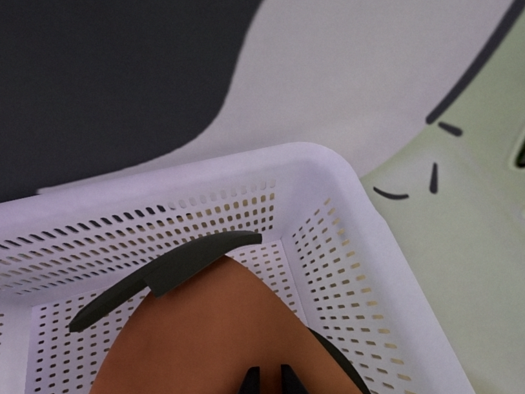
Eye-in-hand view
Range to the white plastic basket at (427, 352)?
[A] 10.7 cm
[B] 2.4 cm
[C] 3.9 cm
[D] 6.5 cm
A

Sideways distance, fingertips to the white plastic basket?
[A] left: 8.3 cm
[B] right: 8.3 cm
B

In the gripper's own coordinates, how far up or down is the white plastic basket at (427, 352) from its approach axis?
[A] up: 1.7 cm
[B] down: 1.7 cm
B

